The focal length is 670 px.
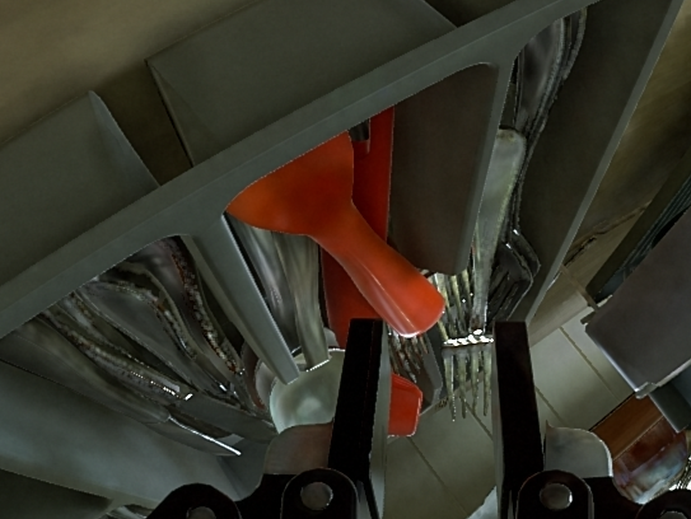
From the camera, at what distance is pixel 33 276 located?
9.3cm

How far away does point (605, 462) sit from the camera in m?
0.105

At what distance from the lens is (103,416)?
21.2 cm

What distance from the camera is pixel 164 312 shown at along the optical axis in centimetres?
16.2

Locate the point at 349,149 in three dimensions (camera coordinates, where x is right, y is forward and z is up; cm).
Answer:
(0.1, 15.8, 2.6)

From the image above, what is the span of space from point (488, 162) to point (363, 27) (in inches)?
1.88

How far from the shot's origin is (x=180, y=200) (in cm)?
9.7

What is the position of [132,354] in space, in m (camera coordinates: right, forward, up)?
(-0.066, 0.201, -0.029)

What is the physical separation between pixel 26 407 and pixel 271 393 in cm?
10.7

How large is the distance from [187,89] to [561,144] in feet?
0.461

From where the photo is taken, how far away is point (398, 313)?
0.229 m

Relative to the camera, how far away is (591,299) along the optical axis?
0.431 metres

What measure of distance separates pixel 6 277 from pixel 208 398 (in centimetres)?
15.1

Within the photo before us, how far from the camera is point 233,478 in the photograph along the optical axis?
0.367m

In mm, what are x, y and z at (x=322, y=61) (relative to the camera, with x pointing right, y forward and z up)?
(-5, 116, 35)

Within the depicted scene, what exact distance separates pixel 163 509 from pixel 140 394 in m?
0.120

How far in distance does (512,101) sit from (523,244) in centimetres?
8.7

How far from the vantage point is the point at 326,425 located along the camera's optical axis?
0.388ft
